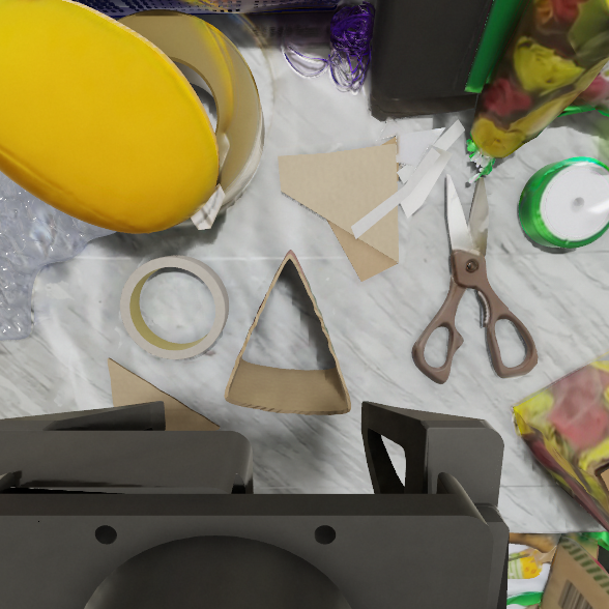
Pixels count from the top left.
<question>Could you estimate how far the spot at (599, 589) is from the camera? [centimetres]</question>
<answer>Close to 42 centimetres.</answer>
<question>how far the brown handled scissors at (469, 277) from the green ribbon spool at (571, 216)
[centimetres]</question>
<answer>Around 10 centimetres.</answer>
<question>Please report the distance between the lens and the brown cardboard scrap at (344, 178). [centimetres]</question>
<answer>35 centimetres or so.</answer>
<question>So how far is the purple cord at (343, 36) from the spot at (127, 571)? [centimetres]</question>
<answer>Looks like 37 centimetres.</answer>
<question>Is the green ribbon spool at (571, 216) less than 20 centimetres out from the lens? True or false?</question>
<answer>false</answer>
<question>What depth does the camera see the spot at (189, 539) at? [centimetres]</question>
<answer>Approximately 7 centimetres.</answer>
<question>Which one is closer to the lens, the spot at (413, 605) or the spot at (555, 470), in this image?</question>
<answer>It looks like the spot at (413, 605) is nearer.</answer>
